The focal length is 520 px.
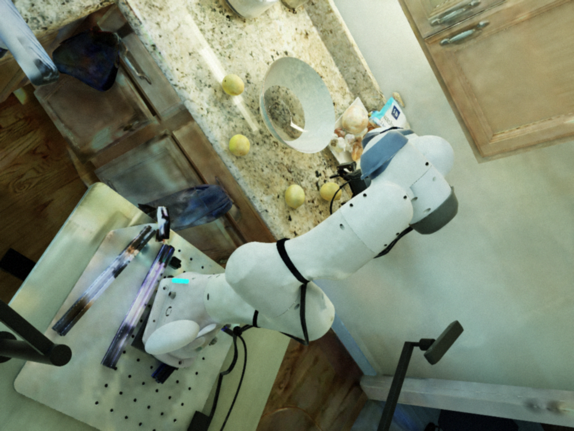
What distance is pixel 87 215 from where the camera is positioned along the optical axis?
1.17m

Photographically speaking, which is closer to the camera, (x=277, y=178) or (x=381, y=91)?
(x=277, y=178)

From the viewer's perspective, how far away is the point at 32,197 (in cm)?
196.4

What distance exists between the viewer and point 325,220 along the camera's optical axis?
954mm

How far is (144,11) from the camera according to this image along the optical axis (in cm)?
135.1

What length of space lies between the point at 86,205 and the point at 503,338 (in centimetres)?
183.1

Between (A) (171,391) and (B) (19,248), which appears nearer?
(A) (171,391)

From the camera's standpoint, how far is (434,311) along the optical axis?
237.3cm

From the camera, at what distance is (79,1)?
48.68 inches

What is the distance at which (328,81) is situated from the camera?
180.0 cm

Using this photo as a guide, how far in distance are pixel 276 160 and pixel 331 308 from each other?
0.67 metres

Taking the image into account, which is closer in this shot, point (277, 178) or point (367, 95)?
point (277, 178)

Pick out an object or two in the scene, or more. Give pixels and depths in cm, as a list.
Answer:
- bowl (294, 103): 164.6 cm
- onion (357, 123): 172.7 cm

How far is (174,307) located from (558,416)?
73.51 inches

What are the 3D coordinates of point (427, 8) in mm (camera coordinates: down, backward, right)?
(-492, -1232, 334)

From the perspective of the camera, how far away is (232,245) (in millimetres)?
1745

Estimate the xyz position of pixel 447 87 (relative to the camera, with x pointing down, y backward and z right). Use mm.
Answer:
(-328, -1326, 411)

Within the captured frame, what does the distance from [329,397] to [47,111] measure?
6.506 ft
